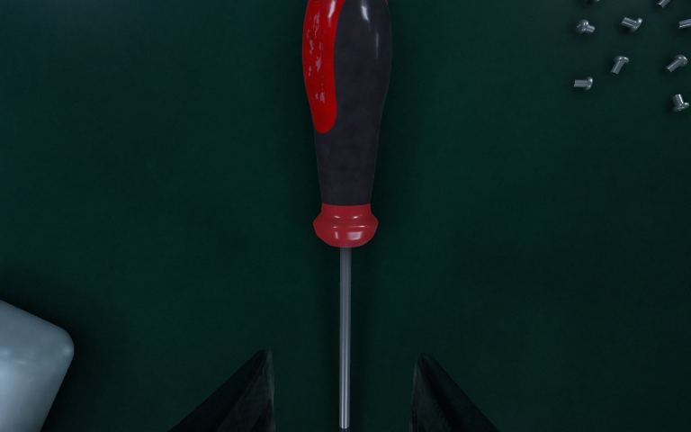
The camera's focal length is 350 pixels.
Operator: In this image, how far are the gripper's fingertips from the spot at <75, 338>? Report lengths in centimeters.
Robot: 15.1
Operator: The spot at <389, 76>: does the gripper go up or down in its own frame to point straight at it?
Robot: up
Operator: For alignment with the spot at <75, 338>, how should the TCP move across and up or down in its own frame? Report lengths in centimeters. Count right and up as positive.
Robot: -13.1, -4.4
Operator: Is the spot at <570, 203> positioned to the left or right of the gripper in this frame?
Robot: right
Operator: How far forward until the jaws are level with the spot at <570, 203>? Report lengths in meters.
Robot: 0.079
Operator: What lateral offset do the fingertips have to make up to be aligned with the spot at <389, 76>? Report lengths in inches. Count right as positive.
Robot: +0.6
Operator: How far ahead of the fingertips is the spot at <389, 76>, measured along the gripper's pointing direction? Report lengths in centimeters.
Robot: 7.2
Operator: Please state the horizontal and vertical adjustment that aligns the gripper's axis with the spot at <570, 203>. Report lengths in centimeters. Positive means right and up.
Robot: +10.1, +2.1
